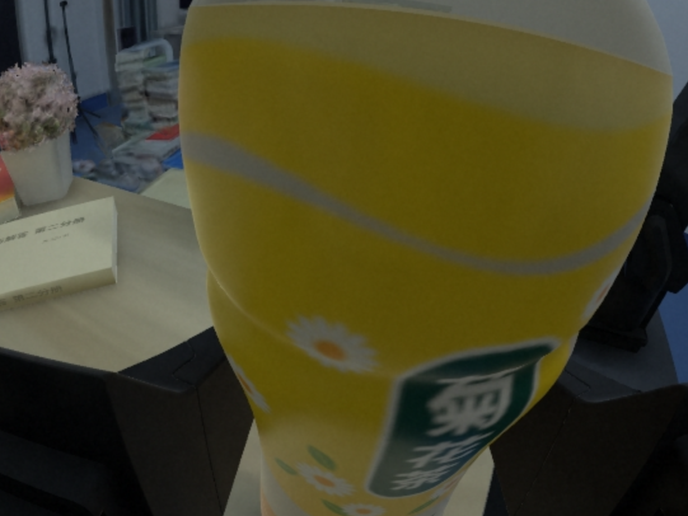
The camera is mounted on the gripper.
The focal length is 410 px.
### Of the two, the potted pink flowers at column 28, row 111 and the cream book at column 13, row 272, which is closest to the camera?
the cream book

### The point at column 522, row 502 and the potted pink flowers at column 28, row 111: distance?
48.4 centimetres

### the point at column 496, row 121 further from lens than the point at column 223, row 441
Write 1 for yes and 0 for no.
0

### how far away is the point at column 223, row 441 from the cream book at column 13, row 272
32.9 centimetres

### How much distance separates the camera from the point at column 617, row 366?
26.2 centimetres

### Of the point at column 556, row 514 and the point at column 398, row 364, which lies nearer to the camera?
the point at column 398, row 364

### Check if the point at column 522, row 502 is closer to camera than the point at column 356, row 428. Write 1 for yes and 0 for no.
0

